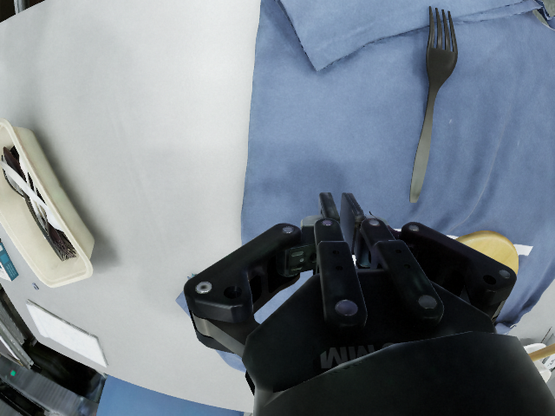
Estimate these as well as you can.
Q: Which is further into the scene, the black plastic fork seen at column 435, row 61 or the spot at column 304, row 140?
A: The farther one is the spot at column 304, row 140.
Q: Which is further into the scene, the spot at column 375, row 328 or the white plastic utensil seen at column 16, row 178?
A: The farther one is the white plastic utensil seen at column 16, row 178.
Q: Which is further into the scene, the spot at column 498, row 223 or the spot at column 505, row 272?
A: The farther one is the spot at column 498, row 223.
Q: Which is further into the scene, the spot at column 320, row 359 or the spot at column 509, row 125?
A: The farther one is the spot at column 509, row 125.
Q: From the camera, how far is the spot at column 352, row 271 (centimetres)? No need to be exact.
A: It's 9 cm away.
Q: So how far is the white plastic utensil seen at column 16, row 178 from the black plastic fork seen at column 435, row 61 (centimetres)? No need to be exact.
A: My estimate is 47 cm.
